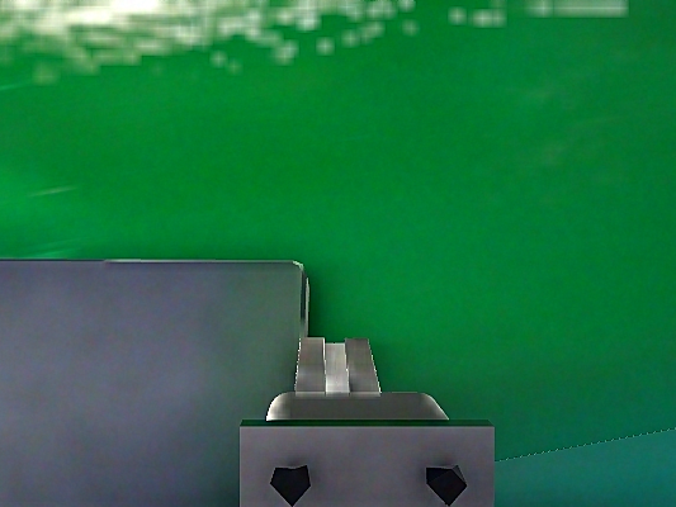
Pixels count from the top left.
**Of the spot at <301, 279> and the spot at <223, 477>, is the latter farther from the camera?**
Nope.

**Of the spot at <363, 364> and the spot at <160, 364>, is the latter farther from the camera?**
Yep.

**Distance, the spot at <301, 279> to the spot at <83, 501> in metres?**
0.089

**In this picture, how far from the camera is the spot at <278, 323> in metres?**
0.152

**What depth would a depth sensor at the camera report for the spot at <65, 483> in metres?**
0.134

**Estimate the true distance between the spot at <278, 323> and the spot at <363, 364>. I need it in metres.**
0.037

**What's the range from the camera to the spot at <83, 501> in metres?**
0.133

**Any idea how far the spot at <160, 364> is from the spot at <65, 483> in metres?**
0.041

